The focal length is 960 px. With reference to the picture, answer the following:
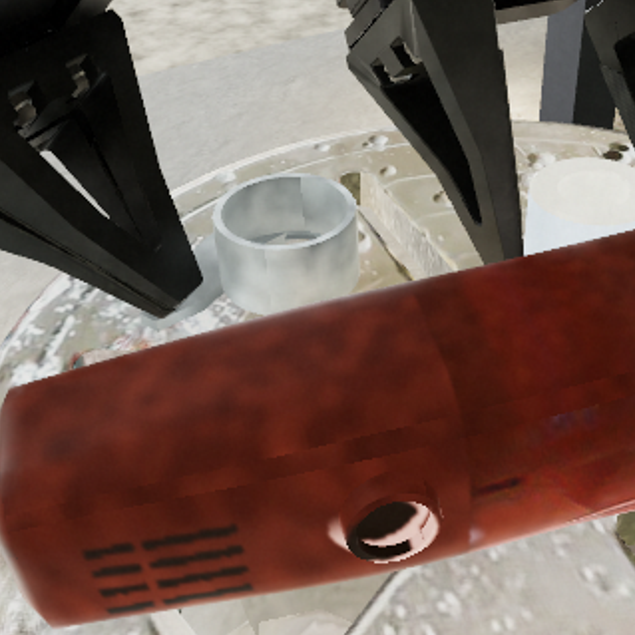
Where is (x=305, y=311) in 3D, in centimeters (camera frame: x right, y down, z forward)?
(-0.2, -0.1, 19.1)

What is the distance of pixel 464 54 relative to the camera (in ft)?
0.737

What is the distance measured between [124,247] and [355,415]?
0.344 ft

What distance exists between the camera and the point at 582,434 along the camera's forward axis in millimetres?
175

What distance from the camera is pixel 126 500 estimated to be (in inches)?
6.67

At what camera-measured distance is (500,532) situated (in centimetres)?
18.8

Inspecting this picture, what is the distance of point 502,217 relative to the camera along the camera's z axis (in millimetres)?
244

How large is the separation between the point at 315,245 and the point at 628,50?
0.119 m

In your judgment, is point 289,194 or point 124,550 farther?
point 289,194

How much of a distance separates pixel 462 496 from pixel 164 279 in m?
0.113

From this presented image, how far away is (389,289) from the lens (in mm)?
194

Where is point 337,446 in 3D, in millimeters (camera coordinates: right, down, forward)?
(4, 22, 170)

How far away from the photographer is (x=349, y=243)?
0.259 meters

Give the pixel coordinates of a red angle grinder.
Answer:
(470,377)

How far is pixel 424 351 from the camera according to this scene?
17.6cm

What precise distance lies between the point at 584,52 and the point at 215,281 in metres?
0.504
